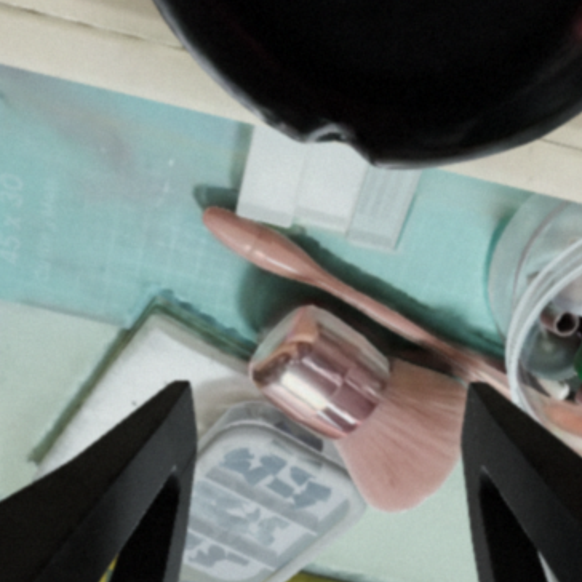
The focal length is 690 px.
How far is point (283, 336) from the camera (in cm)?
23.1
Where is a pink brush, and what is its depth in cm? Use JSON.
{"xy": [418, 440], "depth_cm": 22.9}
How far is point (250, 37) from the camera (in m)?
0.114
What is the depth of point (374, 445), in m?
0.232
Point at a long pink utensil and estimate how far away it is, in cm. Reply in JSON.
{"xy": [293, 266], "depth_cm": 22.7}
